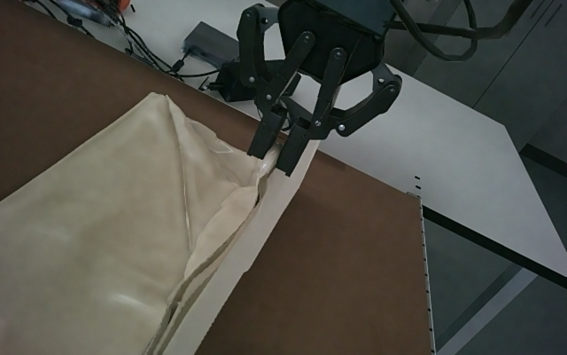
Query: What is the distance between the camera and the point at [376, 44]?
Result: About 36.9 centimetres.
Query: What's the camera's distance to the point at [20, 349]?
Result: About 46.3 centimetres.
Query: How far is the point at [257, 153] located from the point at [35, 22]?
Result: About 68.8 centimetres.
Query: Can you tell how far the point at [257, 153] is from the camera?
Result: About 43.7 centimetres.
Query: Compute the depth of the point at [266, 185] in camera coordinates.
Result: About 42.5 centimetres.
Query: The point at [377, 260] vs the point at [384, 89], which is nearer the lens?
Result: The point at [384, 89].
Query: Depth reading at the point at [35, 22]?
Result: About 92.0 centimetres.
